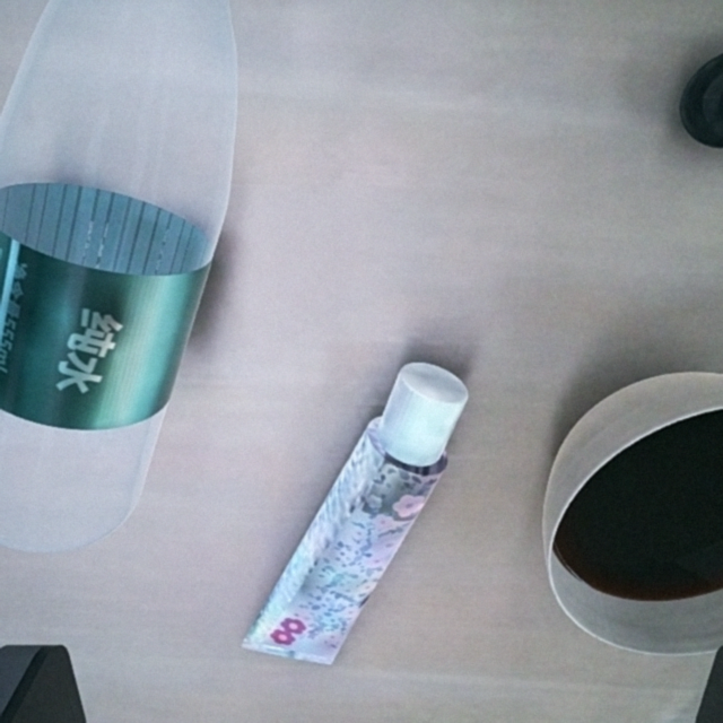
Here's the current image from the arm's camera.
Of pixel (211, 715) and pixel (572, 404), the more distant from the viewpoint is pixel (211, 715).
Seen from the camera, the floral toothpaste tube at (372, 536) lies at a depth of 26.0 centimetres.
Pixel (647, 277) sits 24.1 centimetres from the camera.
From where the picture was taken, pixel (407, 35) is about 20.2 centimetres away.
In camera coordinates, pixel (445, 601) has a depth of 31.9 centimetres.
